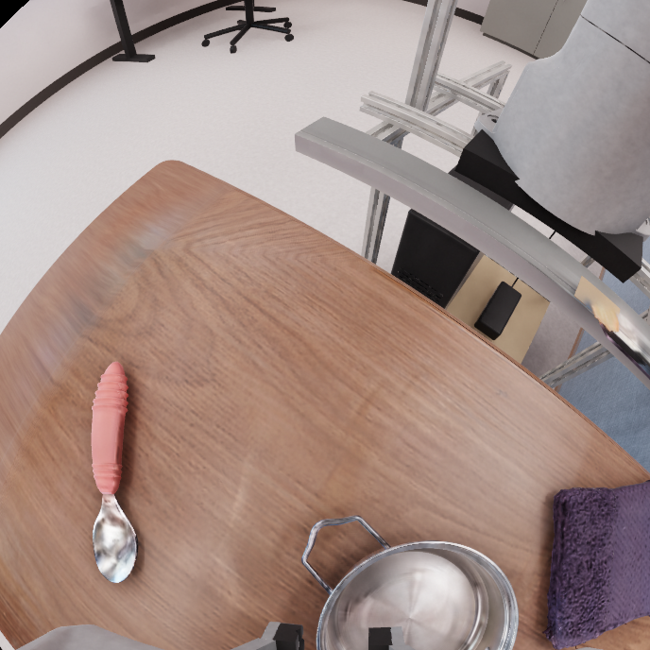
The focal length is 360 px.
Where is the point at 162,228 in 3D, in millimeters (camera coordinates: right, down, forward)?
(-126, -78, 253)

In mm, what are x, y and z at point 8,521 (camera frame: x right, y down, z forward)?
(-234, 120, 156)

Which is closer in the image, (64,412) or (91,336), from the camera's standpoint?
(64,412)

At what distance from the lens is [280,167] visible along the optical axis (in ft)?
3.94

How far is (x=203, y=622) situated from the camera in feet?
0.45

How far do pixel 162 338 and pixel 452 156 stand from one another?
1383 millimetres

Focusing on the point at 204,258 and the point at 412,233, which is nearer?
the point at 204,258

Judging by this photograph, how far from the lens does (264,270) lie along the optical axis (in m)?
0.23

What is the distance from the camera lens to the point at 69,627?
0.233ft

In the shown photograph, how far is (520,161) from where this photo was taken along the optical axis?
0.23 metres

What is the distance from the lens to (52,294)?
23.3 centimetres

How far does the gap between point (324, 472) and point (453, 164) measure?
1359 millimetres

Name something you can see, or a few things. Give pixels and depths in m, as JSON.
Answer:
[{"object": "purple folded towel", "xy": [621, 568], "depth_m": 0.124}, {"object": "spoon", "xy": [106, 447], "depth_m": 0.166}]

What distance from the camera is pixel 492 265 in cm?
81.9

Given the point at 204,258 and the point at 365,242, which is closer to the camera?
the point at 204,258

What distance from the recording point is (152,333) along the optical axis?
21.4 centimetres

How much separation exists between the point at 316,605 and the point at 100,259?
28.1 centimetres

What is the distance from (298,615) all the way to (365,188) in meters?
1.19
